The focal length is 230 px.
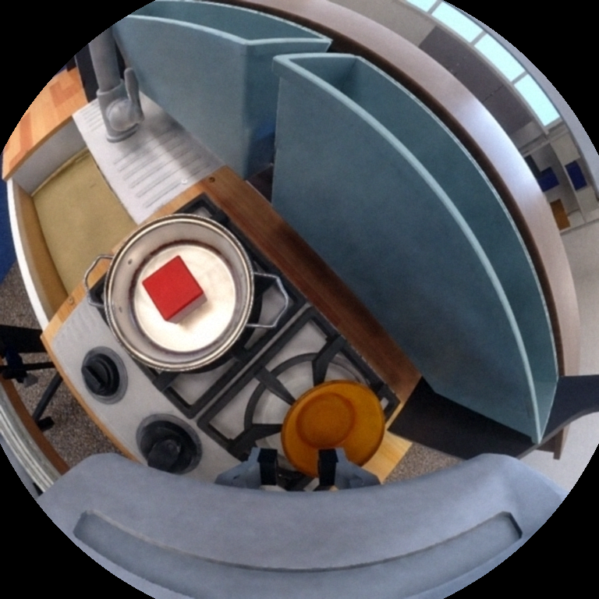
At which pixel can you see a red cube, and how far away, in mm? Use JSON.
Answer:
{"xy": [178, 303], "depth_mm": 119}

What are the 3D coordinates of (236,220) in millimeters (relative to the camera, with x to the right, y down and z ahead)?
(-60, -75, 203)

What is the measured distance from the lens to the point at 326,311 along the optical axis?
0.215 metres

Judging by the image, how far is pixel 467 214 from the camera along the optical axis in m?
0.087

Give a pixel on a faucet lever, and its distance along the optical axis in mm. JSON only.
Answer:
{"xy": [130, 111], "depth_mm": 132}

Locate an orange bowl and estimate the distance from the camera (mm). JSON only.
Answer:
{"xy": [312, 428], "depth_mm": 160}

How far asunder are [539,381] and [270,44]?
0.842ft

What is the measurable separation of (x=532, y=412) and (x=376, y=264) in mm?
123

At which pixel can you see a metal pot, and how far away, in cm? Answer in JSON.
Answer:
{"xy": [207, 246], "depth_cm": 15.8}

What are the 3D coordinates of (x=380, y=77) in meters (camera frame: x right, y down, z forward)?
(0.036, -0.100, 0.064)

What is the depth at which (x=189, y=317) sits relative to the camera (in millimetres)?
148

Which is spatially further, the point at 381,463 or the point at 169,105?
the point at 381,463

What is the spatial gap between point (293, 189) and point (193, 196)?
0.132 m

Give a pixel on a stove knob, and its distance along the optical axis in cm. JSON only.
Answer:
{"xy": [102, 366], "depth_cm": 12.4}

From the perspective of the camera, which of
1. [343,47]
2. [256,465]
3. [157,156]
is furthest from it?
[157,156]

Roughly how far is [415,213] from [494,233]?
0.194 ft

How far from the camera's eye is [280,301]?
191mm

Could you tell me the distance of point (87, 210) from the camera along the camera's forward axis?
0.229 m

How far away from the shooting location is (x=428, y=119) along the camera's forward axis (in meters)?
0.067

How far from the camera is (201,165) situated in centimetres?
20.0

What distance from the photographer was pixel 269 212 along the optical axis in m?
0.215
